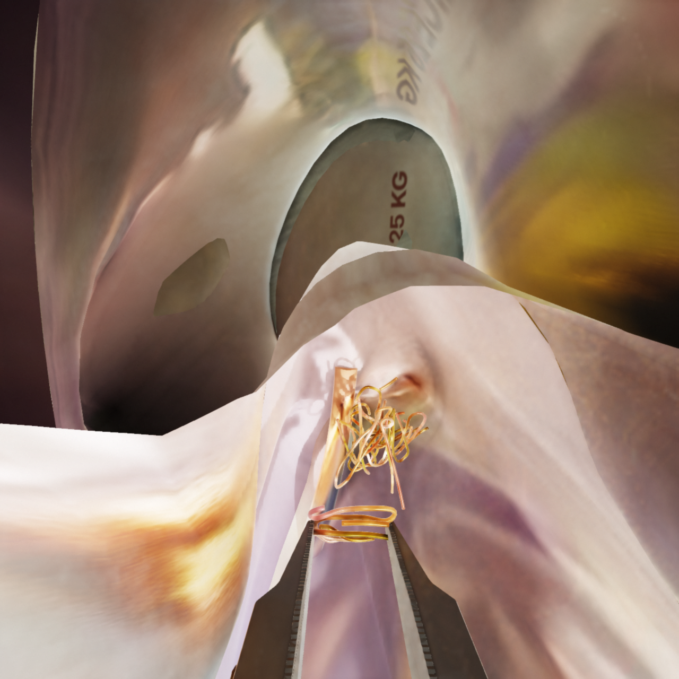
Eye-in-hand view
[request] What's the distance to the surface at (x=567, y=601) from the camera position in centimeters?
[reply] 7.7
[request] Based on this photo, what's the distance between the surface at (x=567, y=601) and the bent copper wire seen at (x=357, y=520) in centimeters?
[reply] 7.7
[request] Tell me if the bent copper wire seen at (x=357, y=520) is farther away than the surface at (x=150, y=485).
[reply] Yes
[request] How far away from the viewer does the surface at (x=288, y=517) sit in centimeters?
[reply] 17.8
